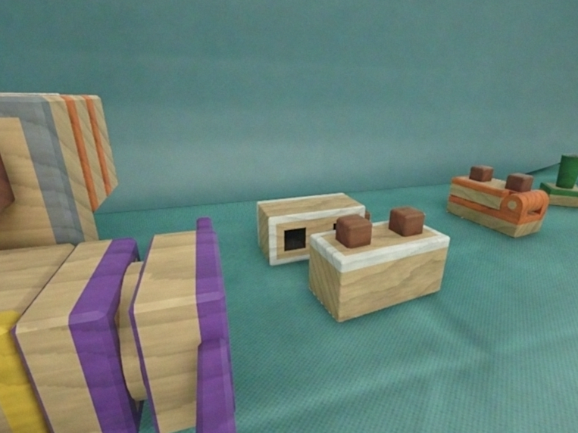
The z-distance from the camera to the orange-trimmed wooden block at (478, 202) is 9.7 inches.
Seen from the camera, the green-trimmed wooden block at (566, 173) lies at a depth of 11.3 inches.
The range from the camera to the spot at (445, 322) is 5.6 inches.
